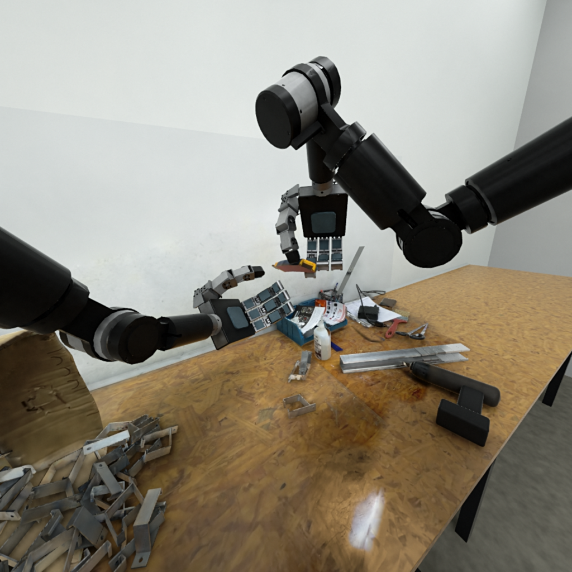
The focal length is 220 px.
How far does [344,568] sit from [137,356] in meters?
0.367

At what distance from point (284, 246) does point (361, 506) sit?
17.73 inches

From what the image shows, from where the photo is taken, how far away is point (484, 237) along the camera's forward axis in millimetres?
1679

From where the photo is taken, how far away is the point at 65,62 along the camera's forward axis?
44.5 centimetres

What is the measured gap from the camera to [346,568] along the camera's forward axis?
269 mm

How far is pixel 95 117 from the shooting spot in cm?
48.4

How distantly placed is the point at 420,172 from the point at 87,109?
1.294 meters

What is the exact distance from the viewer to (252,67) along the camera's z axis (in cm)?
61.7

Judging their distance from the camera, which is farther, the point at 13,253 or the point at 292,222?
the point at 292,222

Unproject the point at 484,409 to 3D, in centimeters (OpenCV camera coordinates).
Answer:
(42.2, 26.4, 46.5)

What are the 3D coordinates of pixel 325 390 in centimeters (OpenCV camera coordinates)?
(9.9, 26.0, 54.1)

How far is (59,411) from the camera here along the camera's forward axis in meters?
0.383

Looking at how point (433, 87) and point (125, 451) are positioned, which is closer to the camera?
point (125, 451)

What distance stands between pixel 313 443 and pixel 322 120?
53.6 cm

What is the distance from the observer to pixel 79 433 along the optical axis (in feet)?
1.351

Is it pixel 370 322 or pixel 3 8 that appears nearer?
pixel 3 8

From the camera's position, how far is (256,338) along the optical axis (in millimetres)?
795
